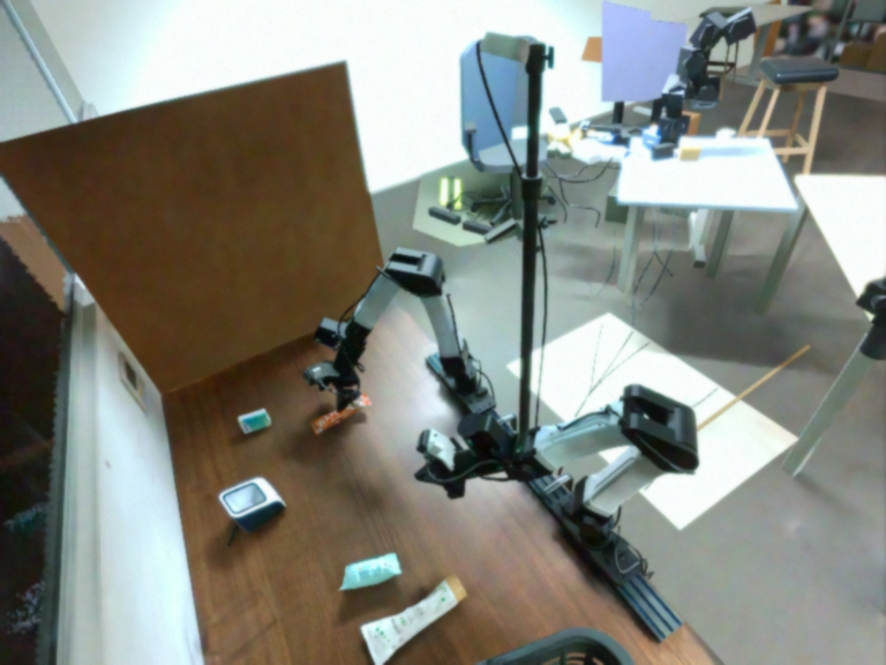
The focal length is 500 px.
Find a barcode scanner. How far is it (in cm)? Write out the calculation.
Position in the image: (261, 498)
Edge pixels: (233, 487), (258, 528)
Size in the image = sqrt((258 - 233)^2 + (528 - 487)^2) = 48 px
Real size ≈ 11.0 cm
Depth = focal length * real size / size in the image = 500 * 11.0 / 48 = 114.6 cm
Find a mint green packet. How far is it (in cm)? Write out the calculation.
Position in the image: (367, 573)
Edge pixels: (343, 579), (399, 564)
Size in the image = sqrt((399 - 343)^2 + (579 - 564)^2) = 58 px
Real size ≈ 11.4 cm
Depth = focal length * real size / size in the image = 500 * 11.4 / 58 = 98.3 cm
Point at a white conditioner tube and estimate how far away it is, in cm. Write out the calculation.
Position in the image: (389, 636)
Edge pixels: (368, 647), (464, 591)
Size in the image = sqrt((464 - 368)^2 + (647 - 591)^2) = 111 px
Real size ≈ 20.4 cm
Depth = focal length * real size / size in the image = 500 * 20.4 / 111 = 91.9 cm
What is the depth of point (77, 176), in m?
1.112
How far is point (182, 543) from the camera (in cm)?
113.4
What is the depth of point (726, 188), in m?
2.159
